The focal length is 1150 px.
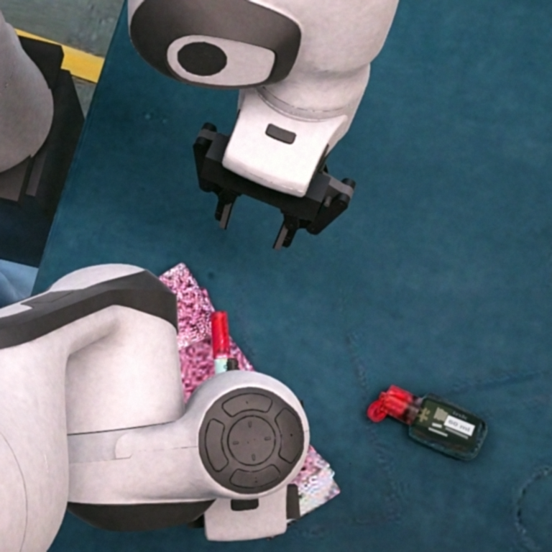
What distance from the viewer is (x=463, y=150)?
1207 mm

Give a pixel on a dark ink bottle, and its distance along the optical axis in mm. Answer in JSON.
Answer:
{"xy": [458, 440], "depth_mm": 1115}

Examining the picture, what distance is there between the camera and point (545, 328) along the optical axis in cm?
117.5

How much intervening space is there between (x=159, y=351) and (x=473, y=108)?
1.874ft

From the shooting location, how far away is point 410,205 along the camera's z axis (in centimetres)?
119.1

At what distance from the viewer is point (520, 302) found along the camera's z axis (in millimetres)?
1179

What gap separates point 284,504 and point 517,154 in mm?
512

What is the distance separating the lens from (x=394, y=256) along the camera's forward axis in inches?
46.44

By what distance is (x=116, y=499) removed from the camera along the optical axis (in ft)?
2.489

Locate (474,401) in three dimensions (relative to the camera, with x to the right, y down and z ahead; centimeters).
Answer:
(20.1, 12.7, 115.6)

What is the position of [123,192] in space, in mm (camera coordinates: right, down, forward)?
(-157, -85, 1175)

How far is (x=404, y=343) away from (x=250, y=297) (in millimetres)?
163

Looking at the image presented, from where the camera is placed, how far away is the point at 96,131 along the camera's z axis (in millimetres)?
1186

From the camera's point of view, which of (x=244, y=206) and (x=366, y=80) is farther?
(x=244, y=206)

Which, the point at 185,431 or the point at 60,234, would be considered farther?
the point at 60,234

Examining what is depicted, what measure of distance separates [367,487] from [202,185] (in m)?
0.367

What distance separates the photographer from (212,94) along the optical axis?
3.942 feet

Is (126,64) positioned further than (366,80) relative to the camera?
Yes
